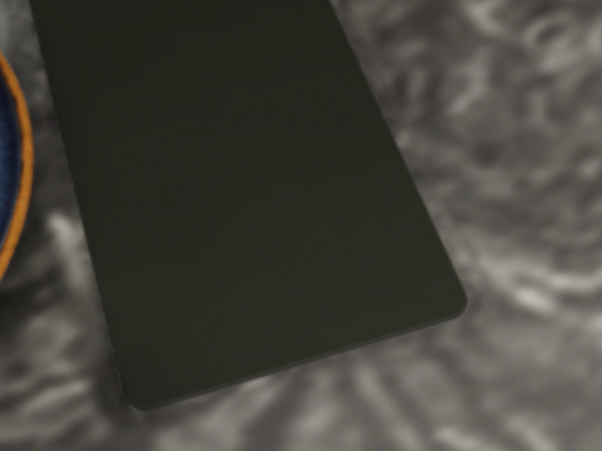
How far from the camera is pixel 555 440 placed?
0.979 ft

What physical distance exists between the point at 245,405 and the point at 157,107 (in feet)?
0.436

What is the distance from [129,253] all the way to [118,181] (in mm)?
33

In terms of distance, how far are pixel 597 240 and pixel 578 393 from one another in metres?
0.063

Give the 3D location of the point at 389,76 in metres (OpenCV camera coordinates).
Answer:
(0.039, -0.066, 0.361)

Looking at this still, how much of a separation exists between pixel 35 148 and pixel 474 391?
0.203m

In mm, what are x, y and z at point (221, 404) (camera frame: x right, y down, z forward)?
(-29, 66, 296)

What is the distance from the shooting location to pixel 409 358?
30.8 cm

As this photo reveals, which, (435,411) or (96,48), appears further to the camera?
(96,48)

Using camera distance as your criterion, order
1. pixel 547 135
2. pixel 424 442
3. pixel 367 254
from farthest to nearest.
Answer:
1. pixel 547 135
2. pixel 367 254
3. pixel 424 442

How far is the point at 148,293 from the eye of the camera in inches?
12.11

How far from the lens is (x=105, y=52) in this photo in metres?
0.354

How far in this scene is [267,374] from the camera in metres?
0.299

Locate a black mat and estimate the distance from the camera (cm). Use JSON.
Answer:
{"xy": [219, 157], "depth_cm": 33.4}

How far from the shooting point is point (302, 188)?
33.0 cm

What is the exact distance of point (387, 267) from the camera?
0.318 m

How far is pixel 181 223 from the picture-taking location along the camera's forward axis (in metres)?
0.321

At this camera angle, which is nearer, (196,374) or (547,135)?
(196,374)
